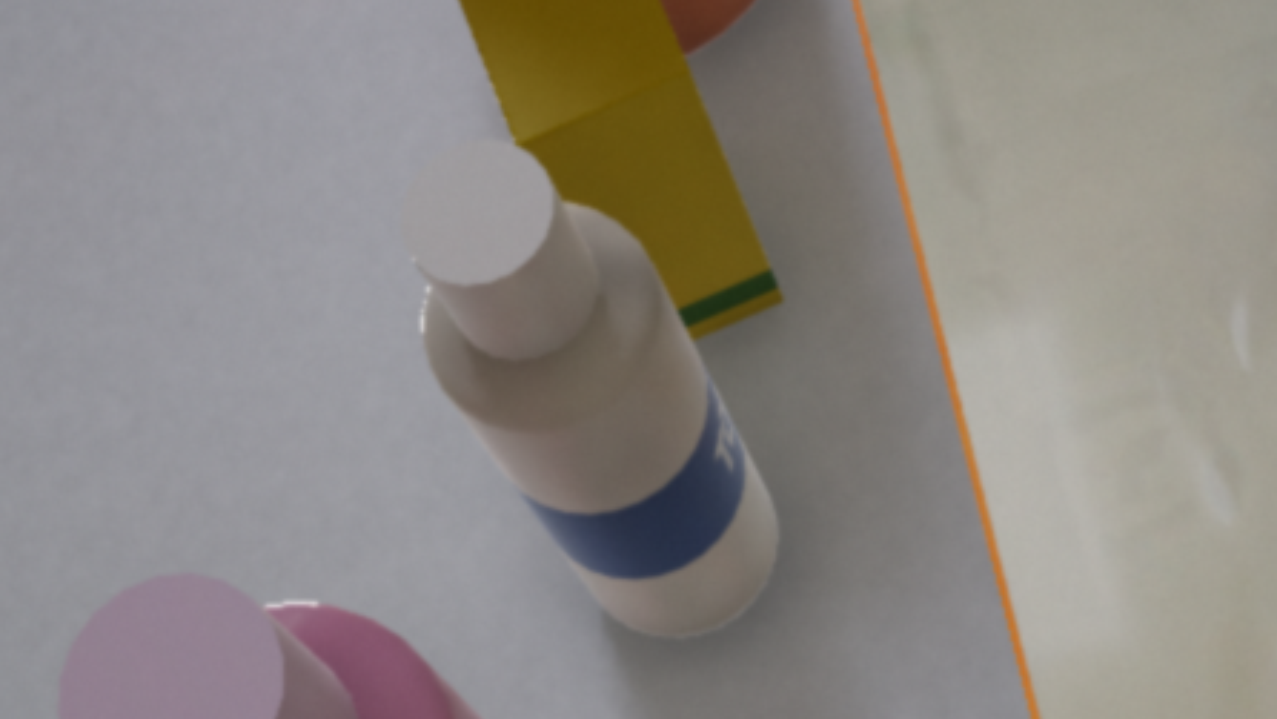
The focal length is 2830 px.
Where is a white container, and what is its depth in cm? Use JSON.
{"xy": [651, 468], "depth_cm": 32.2}
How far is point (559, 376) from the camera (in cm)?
30.1
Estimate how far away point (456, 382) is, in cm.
30.5
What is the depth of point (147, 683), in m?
0.221
